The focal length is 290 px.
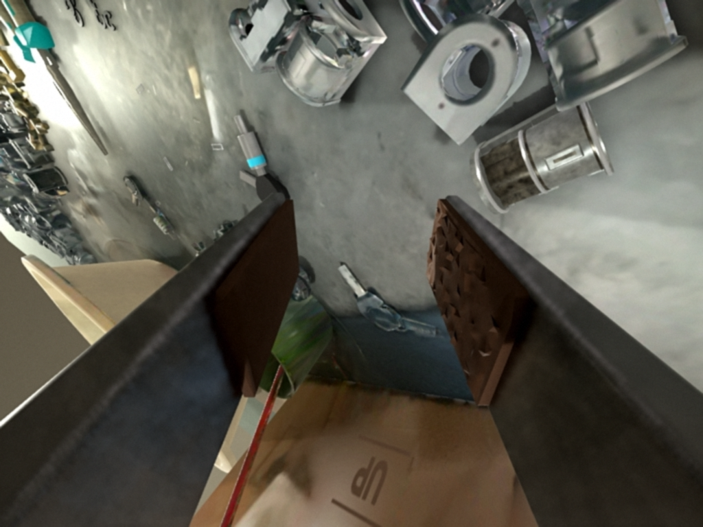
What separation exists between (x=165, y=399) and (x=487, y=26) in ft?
0.355

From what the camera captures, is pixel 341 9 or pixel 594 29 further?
pixel 341 9

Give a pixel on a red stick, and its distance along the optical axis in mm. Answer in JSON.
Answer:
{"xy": [246, 464], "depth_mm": 181}

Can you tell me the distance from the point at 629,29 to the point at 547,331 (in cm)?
8.9

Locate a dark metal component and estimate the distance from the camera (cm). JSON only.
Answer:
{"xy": [44, 180], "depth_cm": 42.2}

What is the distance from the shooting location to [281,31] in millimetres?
118

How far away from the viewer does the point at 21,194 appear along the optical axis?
488 mm

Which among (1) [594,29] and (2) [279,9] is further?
(2) [279,9]

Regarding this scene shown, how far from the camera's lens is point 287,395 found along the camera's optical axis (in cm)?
24.2

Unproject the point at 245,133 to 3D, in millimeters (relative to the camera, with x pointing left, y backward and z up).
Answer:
(69, -187, 84)

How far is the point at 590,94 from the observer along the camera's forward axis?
0.265 feet

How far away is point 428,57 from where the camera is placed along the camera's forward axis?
0.089 meters

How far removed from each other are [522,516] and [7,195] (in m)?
0.776

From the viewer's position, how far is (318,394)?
31.0cm

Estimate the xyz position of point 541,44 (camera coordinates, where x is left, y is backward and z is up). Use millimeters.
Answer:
(-60, -91, 69)

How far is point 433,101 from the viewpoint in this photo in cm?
9.4

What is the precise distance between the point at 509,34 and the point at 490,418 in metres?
0.217

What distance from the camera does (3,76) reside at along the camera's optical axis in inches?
13.20

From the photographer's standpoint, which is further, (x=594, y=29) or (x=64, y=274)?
(x=64, y=274)
